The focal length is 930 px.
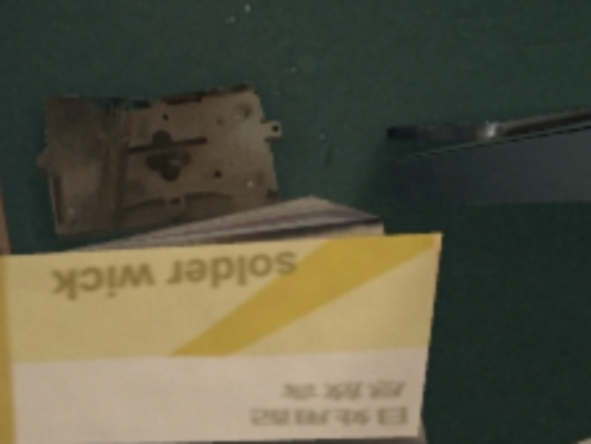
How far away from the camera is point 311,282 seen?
429 millimetres

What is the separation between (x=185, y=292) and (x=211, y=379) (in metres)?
0.040

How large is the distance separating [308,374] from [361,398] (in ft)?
0.091

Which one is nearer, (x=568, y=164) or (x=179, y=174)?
(x=568, y=164)

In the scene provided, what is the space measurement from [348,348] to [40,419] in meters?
0.138

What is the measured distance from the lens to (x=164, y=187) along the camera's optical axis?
1.818ft

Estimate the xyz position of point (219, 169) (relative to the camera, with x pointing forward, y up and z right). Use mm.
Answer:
(563, 31, -45)

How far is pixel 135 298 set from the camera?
0.404m

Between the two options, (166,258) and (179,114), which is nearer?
(166,258)

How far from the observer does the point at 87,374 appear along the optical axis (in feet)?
1.248

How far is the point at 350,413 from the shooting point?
0.419m

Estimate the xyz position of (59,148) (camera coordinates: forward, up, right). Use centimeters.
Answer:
(54.9, 4.2, -13.6)

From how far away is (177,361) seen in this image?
39.6cm

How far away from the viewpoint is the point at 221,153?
56.6 centimetres

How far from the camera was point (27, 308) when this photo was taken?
15.26 inches

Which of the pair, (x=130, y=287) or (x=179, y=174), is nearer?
(x=130, y=287)

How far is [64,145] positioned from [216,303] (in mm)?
187
